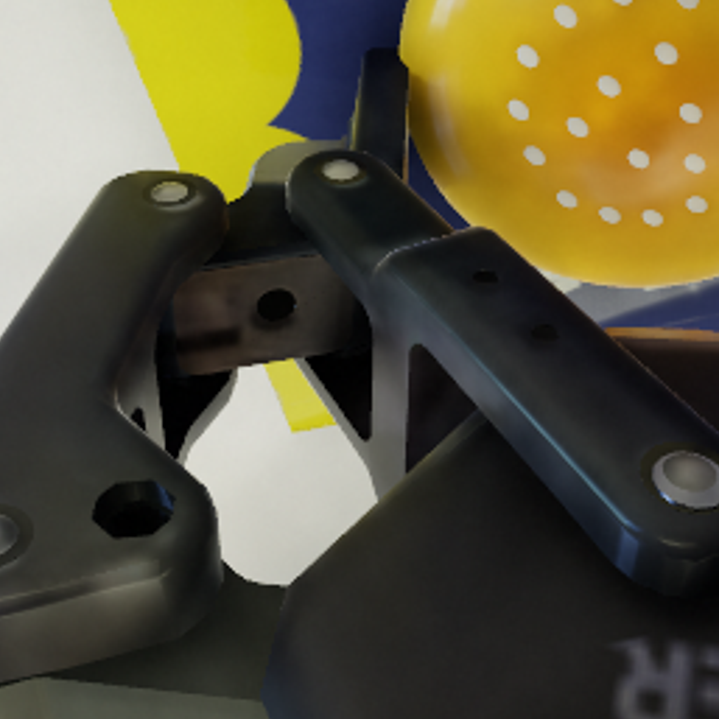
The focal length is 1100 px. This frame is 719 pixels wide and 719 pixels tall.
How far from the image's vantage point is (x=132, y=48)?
161 mm

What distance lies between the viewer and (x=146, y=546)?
8.0cm

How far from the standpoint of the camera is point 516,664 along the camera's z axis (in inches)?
2.92

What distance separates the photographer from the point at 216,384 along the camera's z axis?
0.127 meters

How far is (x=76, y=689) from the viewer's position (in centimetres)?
8.2

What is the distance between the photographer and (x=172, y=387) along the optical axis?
12.7 centimetres

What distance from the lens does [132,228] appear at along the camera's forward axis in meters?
0.111
